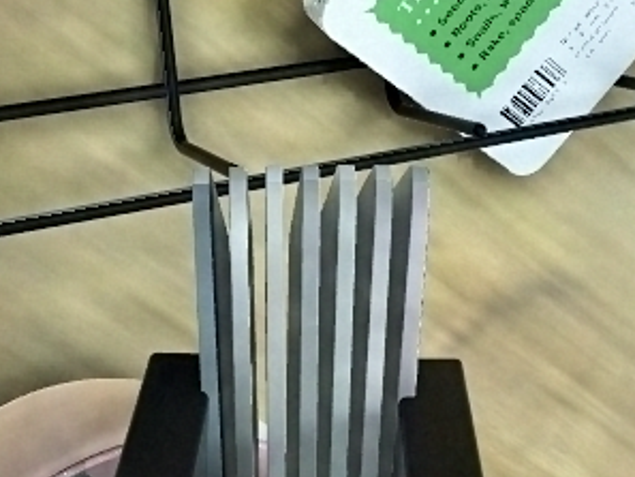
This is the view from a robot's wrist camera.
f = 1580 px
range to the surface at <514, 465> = 50cm
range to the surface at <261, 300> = 46cm
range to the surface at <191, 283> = 45cm
